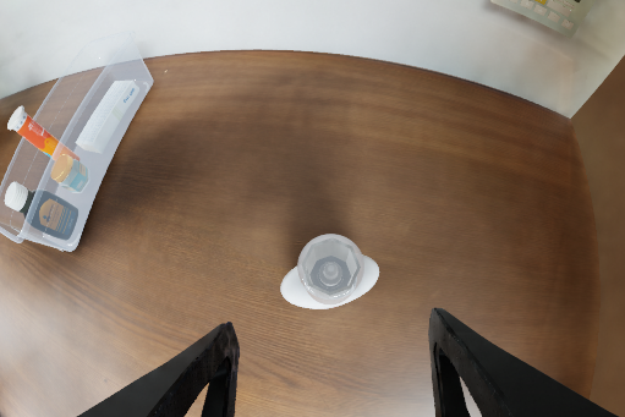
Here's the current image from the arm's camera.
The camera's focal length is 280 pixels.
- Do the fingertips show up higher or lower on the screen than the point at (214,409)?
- higher
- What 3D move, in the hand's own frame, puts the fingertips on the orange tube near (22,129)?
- 378 millimeters to the left, 109 millimeters up, 168 millimeters forward
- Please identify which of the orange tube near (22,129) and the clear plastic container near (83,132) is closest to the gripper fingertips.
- the clear plastic container
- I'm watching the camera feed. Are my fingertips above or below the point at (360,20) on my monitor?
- below
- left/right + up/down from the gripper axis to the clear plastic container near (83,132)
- 289 millimeters to the left, 83 millimeters up
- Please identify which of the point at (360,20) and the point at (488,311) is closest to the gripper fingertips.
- the point at (488,311)
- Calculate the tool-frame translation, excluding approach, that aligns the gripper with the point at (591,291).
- 352 millimeters to the right, 99 millimeters down
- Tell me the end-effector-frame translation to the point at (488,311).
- 172 millimeters to the right, 103 millimeters down, 123 millimeters forward
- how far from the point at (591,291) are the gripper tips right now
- 384 millimeters
